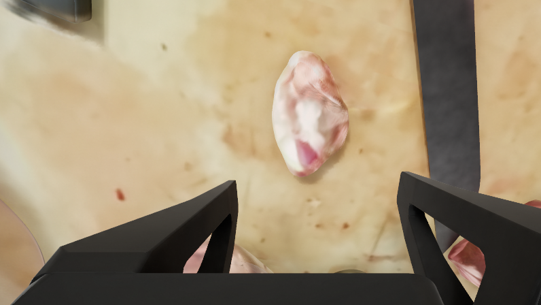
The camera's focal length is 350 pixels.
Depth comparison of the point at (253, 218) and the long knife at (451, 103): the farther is the point at (253, 218).
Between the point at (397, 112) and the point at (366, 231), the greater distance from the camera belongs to the point at (366, 231).
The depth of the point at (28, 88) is 0.195 meters.
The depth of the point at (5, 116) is 0.204 meters.
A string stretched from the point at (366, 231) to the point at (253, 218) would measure 0.074 meters.
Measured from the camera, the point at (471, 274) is 0.221 meters away.
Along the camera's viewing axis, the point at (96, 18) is 0.176 meters out.
